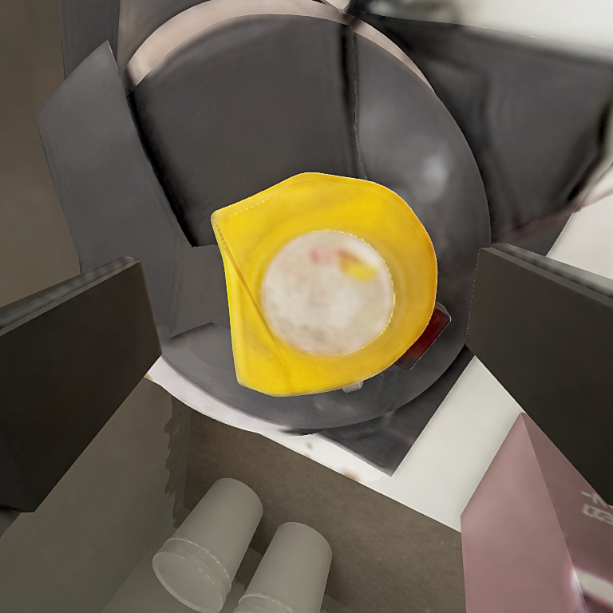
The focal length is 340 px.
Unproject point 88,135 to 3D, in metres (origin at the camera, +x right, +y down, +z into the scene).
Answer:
(-0.111, -0.088, 0.174)

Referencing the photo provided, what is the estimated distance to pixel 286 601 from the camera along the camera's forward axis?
1191mm

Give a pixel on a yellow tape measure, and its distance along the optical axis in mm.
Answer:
[351, 313], 126 mm

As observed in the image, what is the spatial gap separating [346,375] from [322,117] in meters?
0.108

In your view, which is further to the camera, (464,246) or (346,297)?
(464,246)

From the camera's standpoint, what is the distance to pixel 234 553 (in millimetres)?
1292

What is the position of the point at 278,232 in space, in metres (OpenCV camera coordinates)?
(-0.010, -0.027, 0.123)

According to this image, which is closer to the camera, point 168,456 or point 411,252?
point 411,252

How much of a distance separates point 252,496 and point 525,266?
1.660 meters

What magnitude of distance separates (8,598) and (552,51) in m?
1.379

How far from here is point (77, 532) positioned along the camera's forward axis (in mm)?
1019

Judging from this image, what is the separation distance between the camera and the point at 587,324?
53 millimetres

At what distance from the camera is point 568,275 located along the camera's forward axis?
6.2cm

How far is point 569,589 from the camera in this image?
106 millimetres

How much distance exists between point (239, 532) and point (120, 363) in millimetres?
1562

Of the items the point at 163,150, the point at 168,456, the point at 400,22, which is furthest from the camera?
the point at 168,456

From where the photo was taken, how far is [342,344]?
13.1 centimetres

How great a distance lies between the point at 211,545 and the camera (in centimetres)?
124.9
